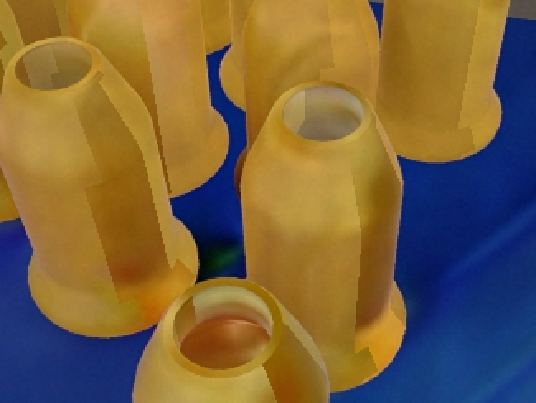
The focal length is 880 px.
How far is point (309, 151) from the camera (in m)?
0.128
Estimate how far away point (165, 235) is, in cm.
16.7
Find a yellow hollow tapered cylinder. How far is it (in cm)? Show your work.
Location: (432, 22)
Opposite edges: (382, 15), (504, 26)
Size in the image = √((504 − 382)² + (26 − 15)²) = 122 px
True size ≈ 2.5 cm
Distance from the camera = focal length × true size ÷ size in the image = 880 × 2.5 ÷ 122 = 18.0 cm
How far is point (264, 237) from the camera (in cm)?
14.0
